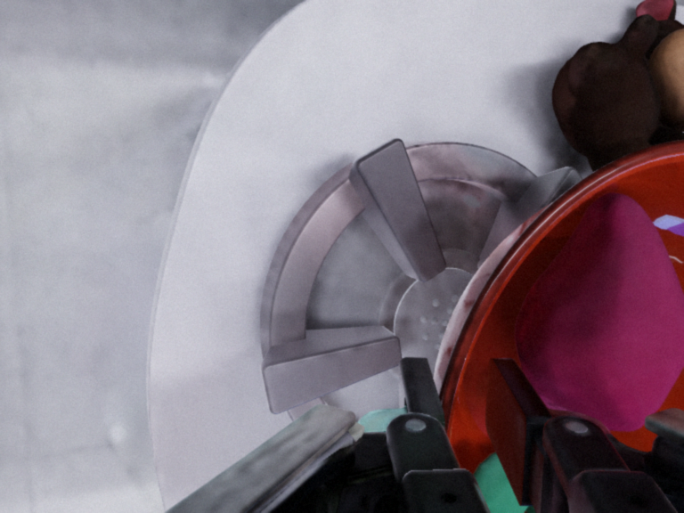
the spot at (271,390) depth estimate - 19 centimetres
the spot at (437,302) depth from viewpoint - 22 centimetres
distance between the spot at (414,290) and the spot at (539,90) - 9 centimetres
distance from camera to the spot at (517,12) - 22 centimetres
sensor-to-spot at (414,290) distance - 21 centimetres
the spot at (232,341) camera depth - 21 centimetres
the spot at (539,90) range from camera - 23 centimetres
